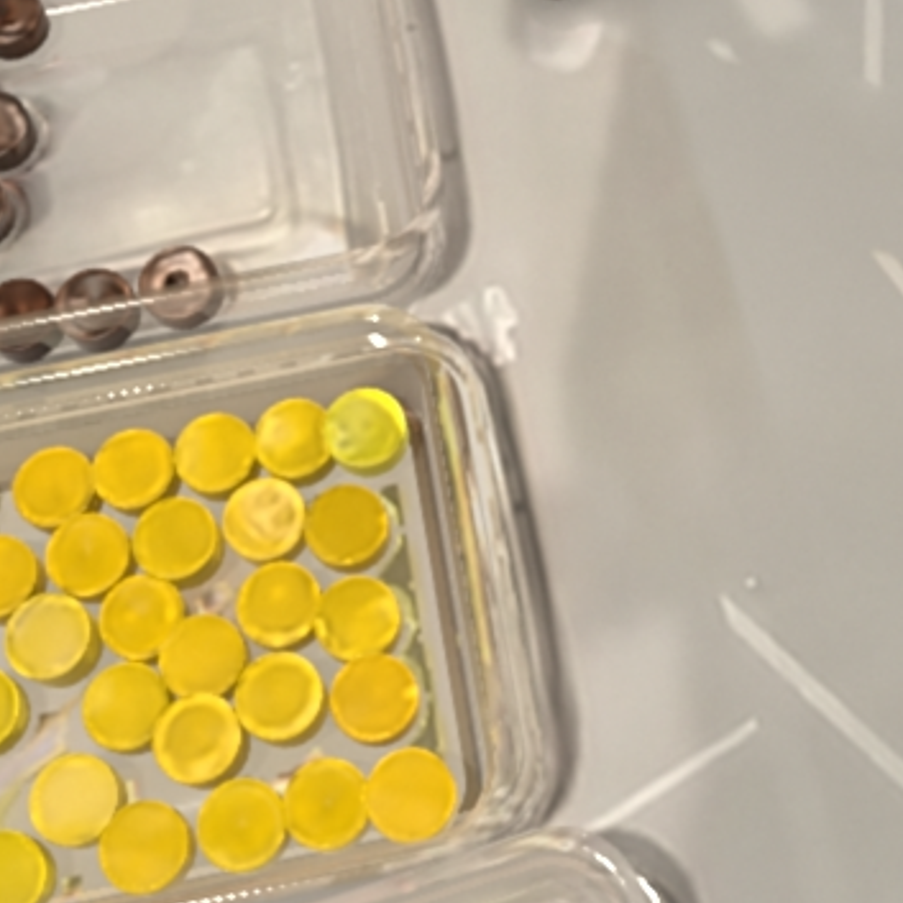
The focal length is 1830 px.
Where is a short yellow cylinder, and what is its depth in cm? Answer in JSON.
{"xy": [139, 454], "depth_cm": 41.4}
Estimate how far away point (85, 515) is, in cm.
40.9
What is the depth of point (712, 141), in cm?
45.6
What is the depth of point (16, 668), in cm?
39.2
